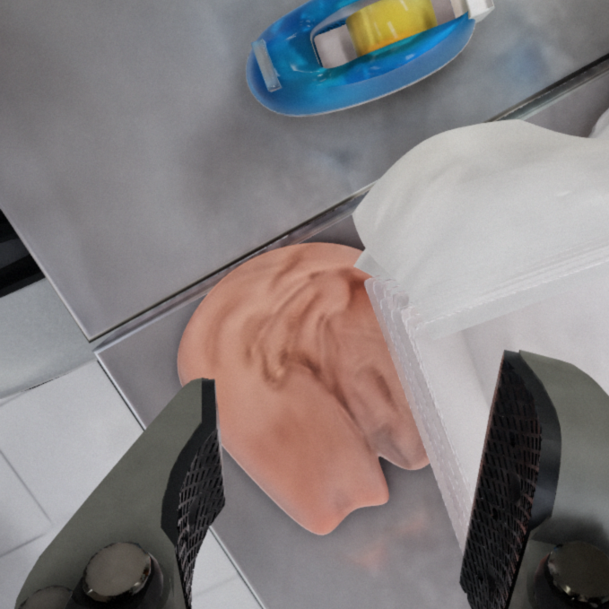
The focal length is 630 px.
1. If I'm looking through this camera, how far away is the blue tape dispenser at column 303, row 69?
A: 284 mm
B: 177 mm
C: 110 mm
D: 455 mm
A
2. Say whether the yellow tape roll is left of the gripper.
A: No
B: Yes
A
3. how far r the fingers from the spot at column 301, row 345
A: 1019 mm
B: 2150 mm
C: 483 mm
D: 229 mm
D
